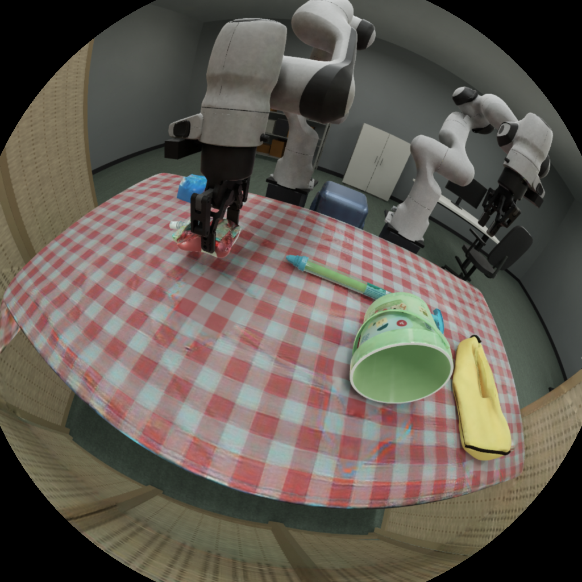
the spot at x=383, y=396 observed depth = 0.297 m
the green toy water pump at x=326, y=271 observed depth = 0.442 m
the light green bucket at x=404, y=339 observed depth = 0.221 m
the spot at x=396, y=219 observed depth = 0.749 m
